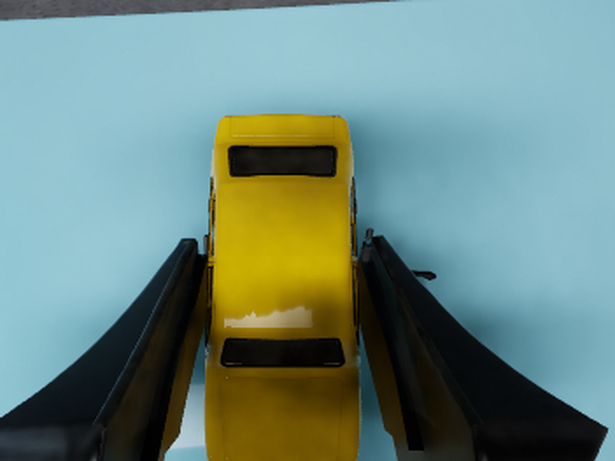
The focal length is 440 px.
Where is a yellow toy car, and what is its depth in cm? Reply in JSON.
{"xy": [307, 409], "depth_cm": 11.9}
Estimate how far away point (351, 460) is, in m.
0.119
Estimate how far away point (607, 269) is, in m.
0.160
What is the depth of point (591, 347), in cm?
15.4
